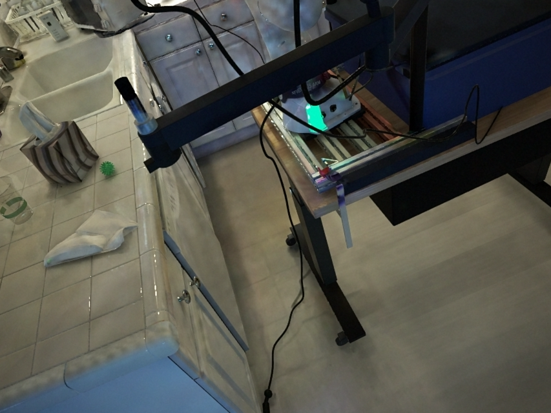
The segment joining point 415,264 and the striped tissue box at 62,164 has a length of 1.4 m.
Measured from the camera, the drawer at 155,44 is 2.1 m away.
Comparing how far the white napkin at 112,226 and point 398,405 are from the camera, the farther is point 398,405.
Between the striped tissue box at 62,164 and point 508,324, the greater distance from the camera belongs to point 508,324.
